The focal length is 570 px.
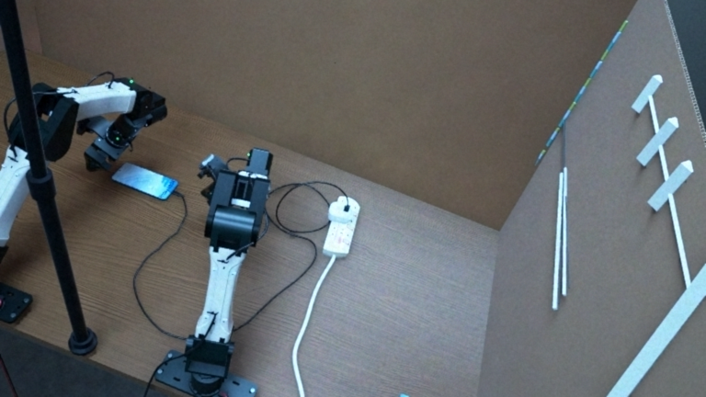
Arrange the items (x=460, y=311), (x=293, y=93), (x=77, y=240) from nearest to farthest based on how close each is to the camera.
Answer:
(x=77, y=240) → (x=460, y=311) → (x=293, y=93)

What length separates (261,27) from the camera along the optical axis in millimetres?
1494

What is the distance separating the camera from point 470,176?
1601mm

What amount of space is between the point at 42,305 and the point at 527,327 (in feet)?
3.31

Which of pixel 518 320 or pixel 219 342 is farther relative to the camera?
pixel 518 320

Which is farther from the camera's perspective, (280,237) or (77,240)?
(280,237)

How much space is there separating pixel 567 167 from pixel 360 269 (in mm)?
564

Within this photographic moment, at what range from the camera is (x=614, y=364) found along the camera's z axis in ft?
2.40

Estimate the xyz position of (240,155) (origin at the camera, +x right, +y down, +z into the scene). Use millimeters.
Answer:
(-330, -125, 1669)

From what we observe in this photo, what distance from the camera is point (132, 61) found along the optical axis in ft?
5.57

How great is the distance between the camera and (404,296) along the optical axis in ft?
4.76

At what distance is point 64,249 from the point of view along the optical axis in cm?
91.9

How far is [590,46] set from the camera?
127.6 cm

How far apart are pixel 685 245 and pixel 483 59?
80.6 centimetres

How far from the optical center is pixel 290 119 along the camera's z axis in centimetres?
166.2

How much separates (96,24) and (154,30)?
0.19 metres

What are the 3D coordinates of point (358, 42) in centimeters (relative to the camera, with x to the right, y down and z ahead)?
(1.3, -39.4, 144.0)
